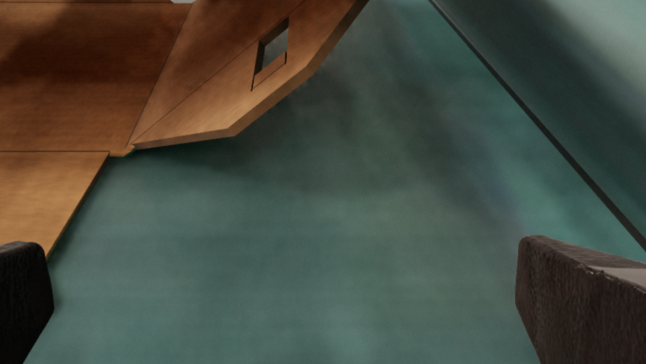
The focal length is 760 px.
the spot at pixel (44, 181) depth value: 212 mm
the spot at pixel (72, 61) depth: 297 mm
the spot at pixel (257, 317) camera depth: 165 mm
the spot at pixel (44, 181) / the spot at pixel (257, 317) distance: 84 mm
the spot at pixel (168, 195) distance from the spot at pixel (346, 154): 57 mm
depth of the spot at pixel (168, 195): 211 mm
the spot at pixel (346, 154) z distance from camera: 234 mm
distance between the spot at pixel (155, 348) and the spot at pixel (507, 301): 78 mm
